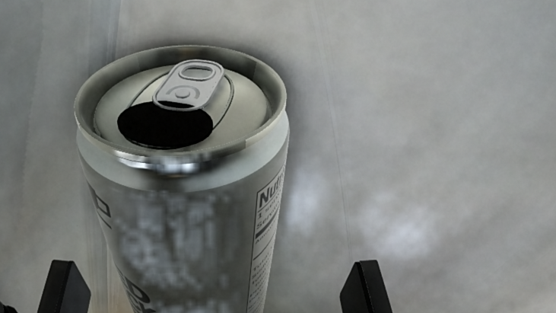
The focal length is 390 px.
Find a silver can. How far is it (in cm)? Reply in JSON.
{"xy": [151, 168], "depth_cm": 8.0}
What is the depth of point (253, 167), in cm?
8.5
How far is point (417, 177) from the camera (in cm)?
12.4
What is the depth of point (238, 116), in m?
0.094
